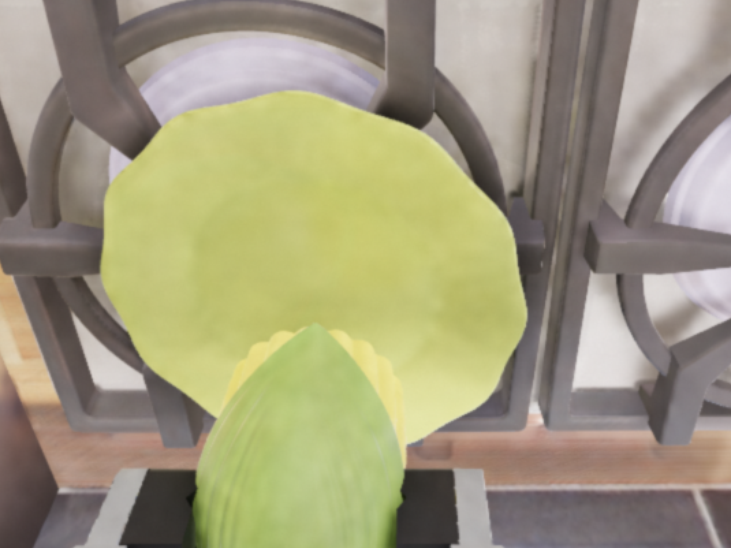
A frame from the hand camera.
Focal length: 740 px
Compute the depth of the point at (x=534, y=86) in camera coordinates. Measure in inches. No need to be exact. 7 in
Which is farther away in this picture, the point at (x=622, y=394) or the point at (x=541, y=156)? the point at (x=622, y=394)
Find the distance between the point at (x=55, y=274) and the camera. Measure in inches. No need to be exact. 7 in
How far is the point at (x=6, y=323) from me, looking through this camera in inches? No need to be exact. 9 in
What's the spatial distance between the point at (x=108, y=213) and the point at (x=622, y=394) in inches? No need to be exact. 6 in
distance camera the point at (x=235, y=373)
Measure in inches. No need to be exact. 6 in
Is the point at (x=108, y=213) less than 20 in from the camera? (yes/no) yes
